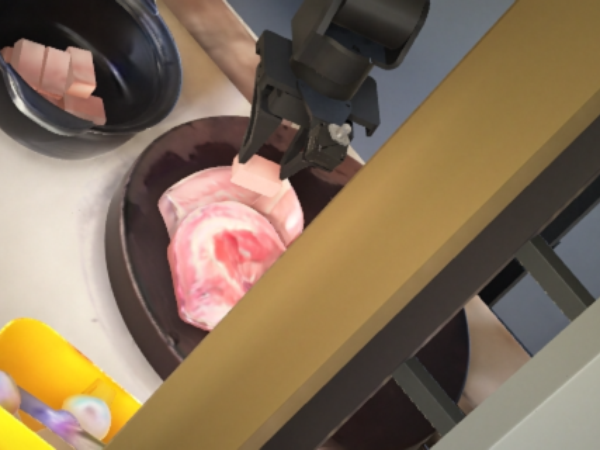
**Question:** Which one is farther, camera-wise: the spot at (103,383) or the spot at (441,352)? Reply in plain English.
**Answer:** Of the spot at (103,383) and the spot at (441,352), the one with the larger depth is the spot at (441,352).

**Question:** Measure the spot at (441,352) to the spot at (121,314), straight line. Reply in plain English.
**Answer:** The distance separating the spot at (441,352) and the spot at (121,314) is roughly 0.29 meters.

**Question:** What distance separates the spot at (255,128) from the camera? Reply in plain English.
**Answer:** From the lens, the spot at (255,128) is about 1.71 meters away.

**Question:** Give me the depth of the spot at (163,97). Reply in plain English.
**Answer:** The spot at (163,97) appears at a camera distance of 1.82 meters.

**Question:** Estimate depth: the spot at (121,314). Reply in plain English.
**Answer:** Relative to the camera, the spot at (121,314) sits at a depth of 1.75 meters.

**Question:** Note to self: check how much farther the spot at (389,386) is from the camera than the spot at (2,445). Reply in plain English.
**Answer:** Along the optical axis, the spot at (389,386) is offset behind the spot at (2,445) by 0.44 meters.

